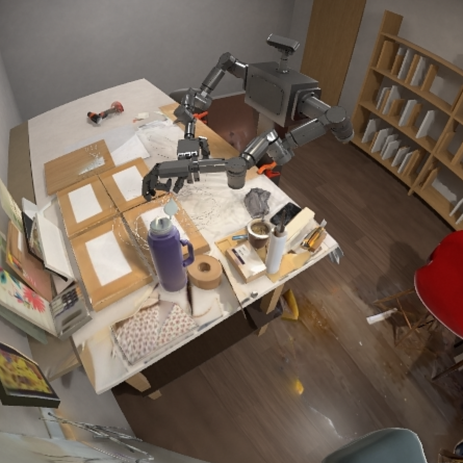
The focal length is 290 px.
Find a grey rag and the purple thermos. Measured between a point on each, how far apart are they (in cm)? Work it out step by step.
Grey rag: pixel (252, 204), depth ≈ 124.3 cm
Purple thermos: pixel (174, 279), depth ≈ 93.5 cm
Gap in the image plane ≈ 40.7 cm
Depth gap = 124.3 − 93.5 = 30.8 cm
Straight-line distance = √(gap in the image plane² + depth gap²) = √(40.7² + 30.8²) = 51.0 cm
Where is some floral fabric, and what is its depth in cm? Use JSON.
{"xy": [146, 324], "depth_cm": 91.8}
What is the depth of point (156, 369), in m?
1.463
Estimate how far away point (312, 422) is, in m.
1.646
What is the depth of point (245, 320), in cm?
167.6
